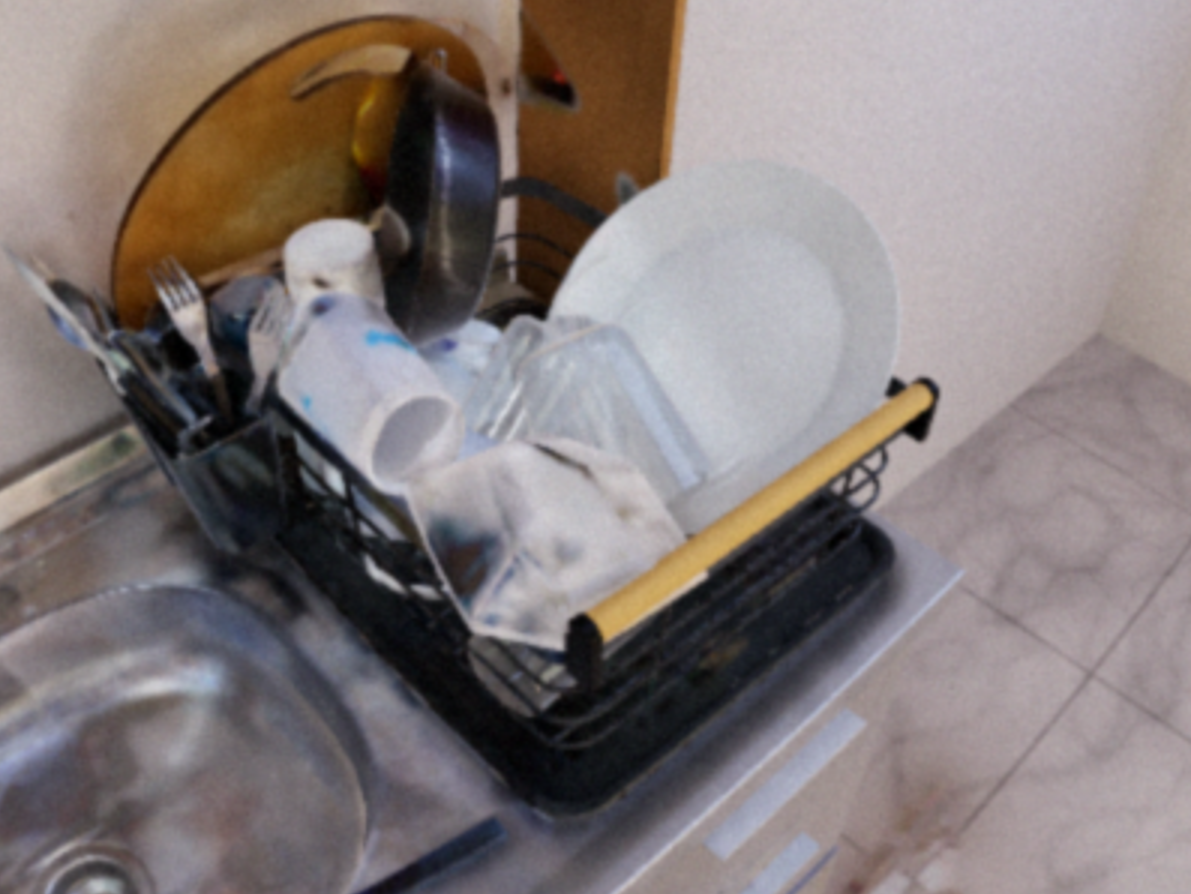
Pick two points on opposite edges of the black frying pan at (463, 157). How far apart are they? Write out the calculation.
True span ~ 15.9 cm
Edge pixels: (426, 344), (455, 81)
Apparent span = sqrt((455 - 426)**2 + (344 - 81)**2) = 265 px
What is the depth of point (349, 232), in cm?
68.1
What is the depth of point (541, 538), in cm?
49.9
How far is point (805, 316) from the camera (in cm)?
70.6
